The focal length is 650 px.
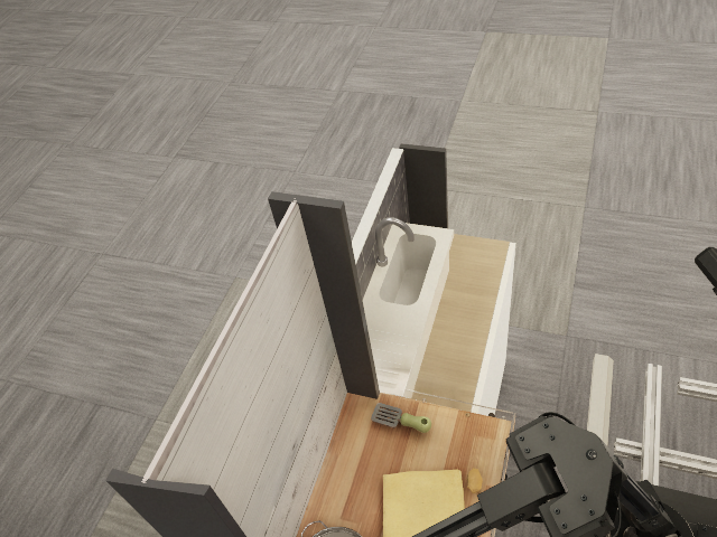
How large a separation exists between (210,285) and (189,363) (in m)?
0.283

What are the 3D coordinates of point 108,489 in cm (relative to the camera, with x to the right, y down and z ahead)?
(-62.2, 55.0, 161.2)

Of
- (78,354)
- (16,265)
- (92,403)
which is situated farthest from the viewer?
(16,265)

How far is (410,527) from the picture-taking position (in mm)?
865

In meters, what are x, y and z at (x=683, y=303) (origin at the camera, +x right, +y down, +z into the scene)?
(0.885, 0.096, 1.765)

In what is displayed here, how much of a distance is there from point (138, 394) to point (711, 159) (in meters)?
1.925

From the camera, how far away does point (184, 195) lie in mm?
2325

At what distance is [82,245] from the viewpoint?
87.19 inches

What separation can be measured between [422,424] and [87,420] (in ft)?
3.829

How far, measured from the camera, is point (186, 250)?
2.138m

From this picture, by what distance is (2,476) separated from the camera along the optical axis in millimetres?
1672

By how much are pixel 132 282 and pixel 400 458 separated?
4.571 ft

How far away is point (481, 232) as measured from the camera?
203.0cm

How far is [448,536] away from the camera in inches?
22.48

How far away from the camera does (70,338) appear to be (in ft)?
6.396

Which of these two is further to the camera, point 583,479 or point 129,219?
point 129,219

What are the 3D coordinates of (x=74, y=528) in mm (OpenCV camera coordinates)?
(-681, 625, 1556)

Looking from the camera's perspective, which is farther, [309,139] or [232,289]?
[309,139]

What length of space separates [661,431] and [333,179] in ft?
4.271

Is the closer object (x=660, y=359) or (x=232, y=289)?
(x=660, y=359)

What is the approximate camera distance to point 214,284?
6.632 feet

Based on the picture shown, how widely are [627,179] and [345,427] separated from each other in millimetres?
1528

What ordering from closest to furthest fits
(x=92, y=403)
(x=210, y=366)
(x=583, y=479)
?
(x=583, y=479), (x=210, y=366), (x=92, y=403)
